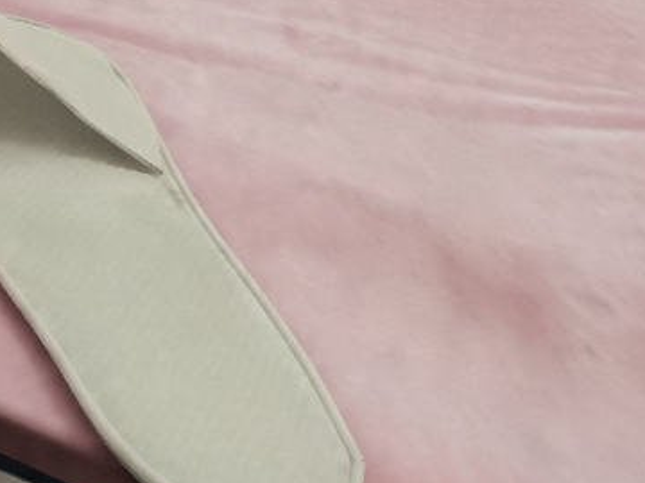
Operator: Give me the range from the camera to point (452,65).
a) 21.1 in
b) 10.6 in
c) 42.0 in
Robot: a
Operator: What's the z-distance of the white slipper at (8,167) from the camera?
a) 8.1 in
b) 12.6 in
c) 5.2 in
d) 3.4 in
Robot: b
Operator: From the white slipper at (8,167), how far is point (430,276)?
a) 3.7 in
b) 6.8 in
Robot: b
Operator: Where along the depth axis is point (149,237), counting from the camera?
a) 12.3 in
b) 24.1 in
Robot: a
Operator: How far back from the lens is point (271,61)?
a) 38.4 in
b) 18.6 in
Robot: b
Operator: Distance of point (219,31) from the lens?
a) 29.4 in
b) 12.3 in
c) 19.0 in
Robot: c
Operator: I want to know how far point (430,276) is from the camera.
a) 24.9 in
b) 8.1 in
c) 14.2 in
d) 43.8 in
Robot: c
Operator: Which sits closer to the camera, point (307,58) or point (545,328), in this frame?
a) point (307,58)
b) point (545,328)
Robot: b
